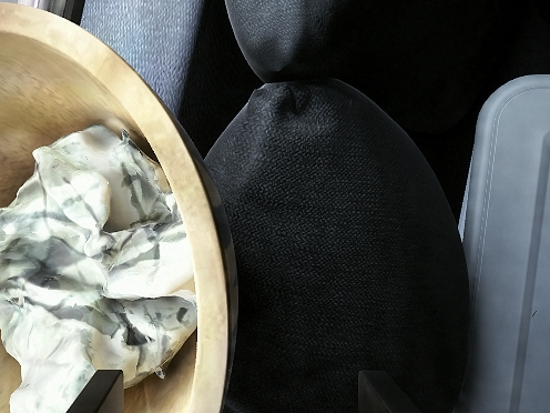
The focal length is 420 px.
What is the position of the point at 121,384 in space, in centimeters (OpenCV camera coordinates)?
(-4.1, 4.8, 11.2)

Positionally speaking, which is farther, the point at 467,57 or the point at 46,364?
the point at 467,57

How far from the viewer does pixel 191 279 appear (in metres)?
0.265

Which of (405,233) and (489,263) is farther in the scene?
(489,263)

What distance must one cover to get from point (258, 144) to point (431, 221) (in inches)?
6.56

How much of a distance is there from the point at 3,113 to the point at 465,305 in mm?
419

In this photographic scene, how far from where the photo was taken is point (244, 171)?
1.039 ft

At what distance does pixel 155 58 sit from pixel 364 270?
0.803 ft

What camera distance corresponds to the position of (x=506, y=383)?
1.483 feet

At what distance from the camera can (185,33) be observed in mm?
350

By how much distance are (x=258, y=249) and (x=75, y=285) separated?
135 millimetres

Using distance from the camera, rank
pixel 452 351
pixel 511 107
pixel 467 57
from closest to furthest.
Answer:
1. pixel 452 351
2. pixel 511 107
3. pixel 467 57

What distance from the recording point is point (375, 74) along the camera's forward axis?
14.53 inches

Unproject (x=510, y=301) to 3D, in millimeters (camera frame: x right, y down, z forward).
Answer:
(231, 93, 448)

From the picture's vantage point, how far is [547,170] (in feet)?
1.438

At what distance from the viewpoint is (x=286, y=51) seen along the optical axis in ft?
0.928

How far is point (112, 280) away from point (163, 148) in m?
0.124

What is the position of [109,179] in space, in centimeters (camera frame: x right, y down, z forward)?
(-11.6, -1.9, 28.7)

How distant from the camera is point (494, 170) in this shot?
44.8cm

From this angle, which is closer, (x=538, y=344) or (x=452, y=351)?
(x=452, y=351)

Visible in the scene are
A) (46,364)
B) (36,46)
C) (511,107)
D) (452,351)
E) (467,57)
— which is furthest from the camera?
(467,57)

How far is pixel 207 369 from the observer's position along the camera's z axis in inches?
6.88

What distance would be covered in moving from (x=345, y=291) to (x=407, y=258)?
0.058m
